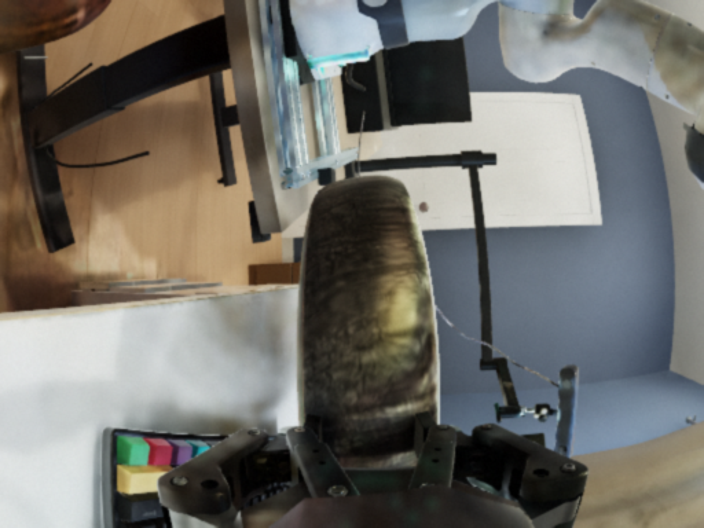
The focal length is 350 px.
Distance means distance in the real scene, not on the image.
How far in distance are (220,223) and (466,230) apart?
1.389 metres

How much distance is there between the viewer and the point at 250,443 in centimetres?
11.9

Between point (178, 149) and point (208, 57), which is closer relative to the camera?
point (208, 57)

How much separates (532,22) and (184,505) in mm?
543

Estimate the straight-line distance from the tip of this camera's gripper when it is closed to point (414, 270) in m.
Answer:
0.088

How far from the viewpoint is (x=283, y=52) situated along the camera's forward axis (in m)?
0.381

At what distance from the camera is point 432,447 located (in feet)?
0.356

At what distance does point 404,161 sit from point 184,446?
73.5 cm

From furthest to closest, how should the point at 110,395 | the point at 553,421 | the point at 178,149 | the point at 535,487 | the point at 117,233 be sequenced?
the point at 553,421 > the point at 178,149 > the point at 117,233 > the point at 110,395 > the point at 535,487

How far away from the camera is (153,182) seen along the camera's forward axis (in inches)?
43.41

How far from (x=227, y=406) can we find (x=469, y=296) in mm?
1876

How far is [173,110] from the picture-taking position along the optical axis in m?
1.184

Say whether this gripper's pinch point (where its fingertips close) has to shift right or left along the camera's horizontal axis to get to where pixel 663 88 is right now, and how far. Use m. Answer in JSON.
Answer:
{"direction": "right", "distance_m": 0.334}

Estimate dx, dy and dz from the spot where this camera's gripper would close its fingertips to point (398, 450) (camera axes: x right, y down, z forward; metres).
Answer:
(0.015, 0.008, -0.022)

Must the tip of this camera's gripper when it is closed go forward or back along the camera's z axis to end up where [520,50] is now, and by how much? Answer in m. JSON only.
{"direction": "forward", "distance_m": 0.198}

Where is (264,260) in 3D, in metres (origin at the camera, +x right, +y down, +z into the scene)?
(-0.515, -0.020, 2.003)

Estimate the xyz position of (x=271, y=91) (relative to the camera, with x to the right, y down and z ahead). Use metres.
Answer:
(-0.103, -0.220, 0.397)

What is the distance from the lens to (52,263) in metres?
0.692

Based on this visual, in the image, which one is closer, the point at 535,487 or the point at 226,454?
the point at 535,487

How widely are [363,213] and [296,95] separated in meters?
0.299

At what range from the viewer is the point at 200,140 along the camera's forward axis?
1.376 meters

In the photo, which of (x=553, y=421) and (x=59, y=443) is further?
(x=553, y=421)

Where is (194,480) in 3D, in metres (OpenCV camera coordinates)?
(-0.048, 0.067, 0.085)

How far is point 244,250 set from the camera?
1.769 m

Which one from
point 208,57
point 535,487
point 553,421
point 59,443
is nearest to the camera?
point 535,487

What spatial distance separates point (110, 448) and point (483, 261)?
702 millimetres

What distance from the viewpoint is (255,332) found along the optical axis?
0.391m
